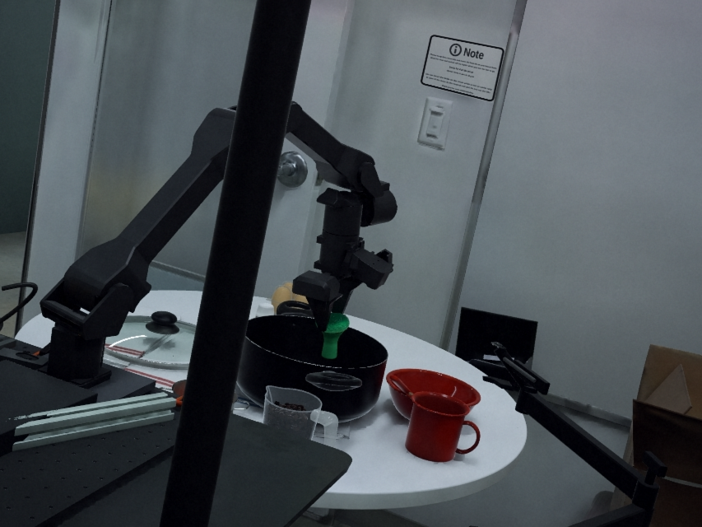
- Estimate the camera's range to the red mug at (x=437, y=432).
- about 4.5 ft
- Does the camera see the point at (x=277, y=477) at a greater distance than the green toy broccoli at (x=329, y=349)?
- no
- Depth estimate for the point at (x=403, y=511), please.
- about 8.2 ft
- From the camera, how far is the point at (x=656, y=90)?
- about 6.9 ft
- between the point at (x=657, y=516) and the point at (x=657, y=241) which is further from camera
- the point at (x=657, y=241)
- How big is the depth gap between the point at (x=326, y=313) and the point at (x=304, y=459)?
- about 1.1 ft
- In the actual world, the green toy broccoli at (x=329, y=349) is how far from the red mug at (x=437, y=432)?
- about 0.7 ft
